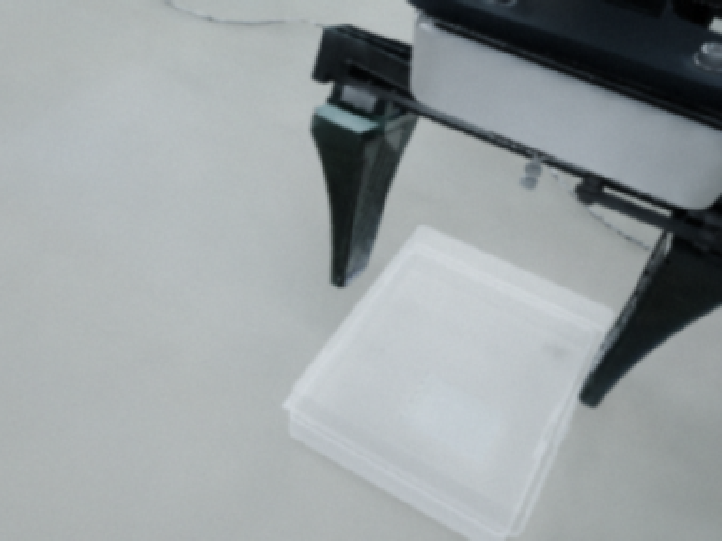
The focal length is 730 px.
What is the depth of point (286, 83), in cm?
44.3
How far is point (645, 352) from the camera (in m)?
0.24
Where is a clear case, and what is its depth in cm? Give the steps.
Pixel: (484, 408)
Opposite edges: (342, 325), (563, 435)
Apparent size = √((563 − 342)² + (435 − 325)²) = 247 px
Real size ≈ 8.8 cm
Depth = focal length × real size ÷ apparent size = 730 × 8.8 ÷ 247 = 26.0 cm
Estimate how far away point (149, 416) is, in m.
0.28
